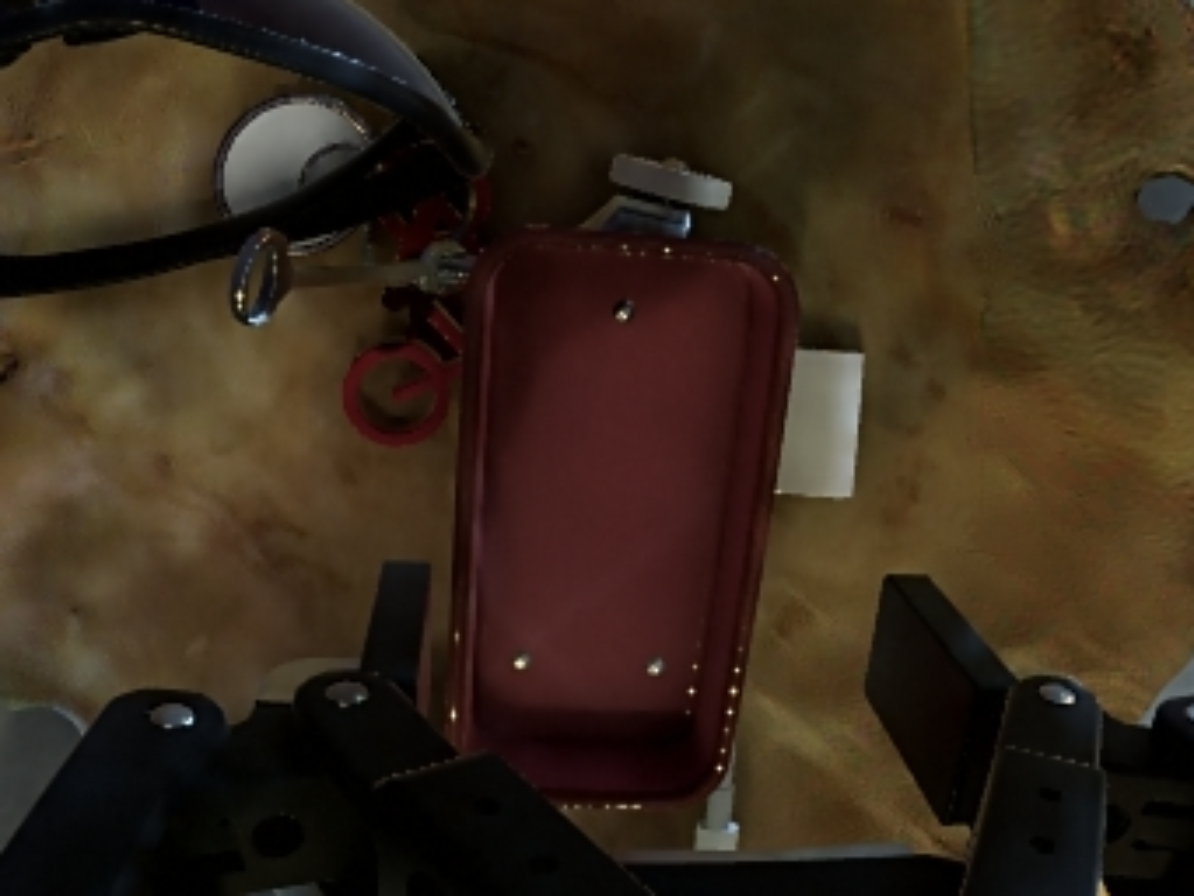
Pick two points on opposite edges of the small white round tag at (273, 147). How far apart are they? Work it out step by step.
Real size: about 2.8 cm
Opposite edges: (213, 178), (353, 108)
Size in the image = sqrt((353 - 213)^2 + (178 - 108)^2) = 157 px
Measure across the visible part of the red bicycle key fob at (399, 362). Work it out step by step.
Real size: about 1.7 cm
Opposite edges: (363, 350), (451, 379)
Size in the image = sqrt((451 - 363)^2 + (379 - 350)^2) = 93 px
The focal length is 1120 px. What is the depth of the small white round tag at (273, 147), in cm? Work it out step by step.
Distance from the camera = focal length * real size / size in the image = 1120 * 2.8 / 157 = 20.0 cm
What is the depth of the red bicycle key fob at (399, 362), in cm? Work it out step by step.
Distance from the camera = focal length * real size / size in the image = 1120 * 1.7 / 93 = 20.5 cm
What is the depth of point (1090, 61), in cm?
15.9
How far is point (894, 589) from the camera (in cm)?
15.8
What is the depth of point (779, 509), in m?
0.22
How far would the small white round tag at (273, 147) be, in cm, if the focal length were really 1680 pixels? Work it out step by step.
Distance from the camera = focal length * real size / size in the image = 1680 * 2.8 / 157 = 30.0 cm
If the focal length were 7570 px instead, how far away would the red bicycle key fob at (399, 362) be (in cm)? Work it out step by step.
Distance from the camera = focal length * real size / size in the image = 7570 * 1.7 / 93 = 138.4 cm
